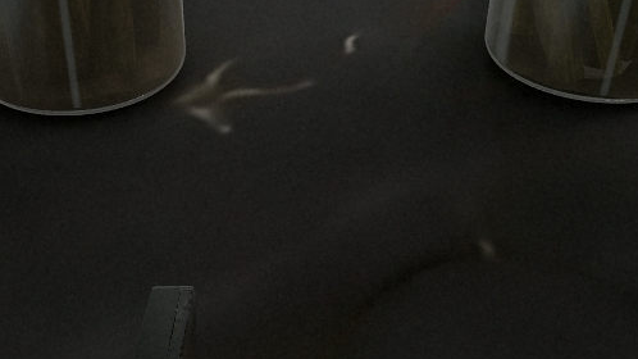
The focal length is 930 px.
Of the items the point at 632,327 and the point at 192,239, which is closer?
the point at 632,327

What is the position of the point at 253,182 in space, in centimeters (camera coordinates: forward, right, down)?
(29.5, -2.1, 0.1)

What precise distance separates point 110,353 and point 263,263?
52mm

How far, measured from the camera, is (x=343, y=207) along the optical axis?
0.936 feet

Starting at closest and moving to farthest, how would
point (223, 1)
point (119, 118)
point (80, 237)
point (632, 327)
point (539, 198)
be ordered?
point (632, 327), point (80, 237), point (539, 198), point (119, 118), point (223, 1)

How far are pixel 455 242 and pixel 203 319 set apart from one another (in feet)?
0.256

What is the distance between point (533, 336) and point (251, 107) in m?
0.137

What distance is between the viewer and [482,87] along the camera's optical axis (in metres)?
0.348

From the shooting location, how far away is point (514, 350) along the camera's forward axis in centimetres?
23.7

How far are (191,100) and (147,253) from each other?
87 millimetres

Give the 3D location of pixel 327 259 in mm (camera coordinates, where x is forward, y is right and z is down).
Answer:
(264, 2, 23)

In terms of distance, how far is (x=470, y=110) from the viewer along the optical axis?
0.335 meters

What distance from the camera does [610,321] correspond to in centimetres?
24.7

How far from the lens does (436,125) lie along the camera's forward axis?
326mm

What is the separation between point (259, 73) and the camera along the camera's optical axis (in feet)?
1.160

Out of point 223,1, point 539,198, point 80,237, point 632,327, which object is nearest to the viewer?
point 632,327

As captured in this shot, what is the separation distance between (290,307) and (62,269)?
0.215 ft

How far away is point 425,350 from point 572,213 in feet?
0.253

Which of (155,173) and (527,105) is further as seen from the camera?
(527,105)

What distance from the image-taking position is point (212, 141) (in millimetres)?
314

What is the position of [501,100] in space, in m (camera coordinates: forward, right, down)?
(0.341, 0.065, -0.028)

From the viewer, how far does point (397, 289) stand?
0.255 meters
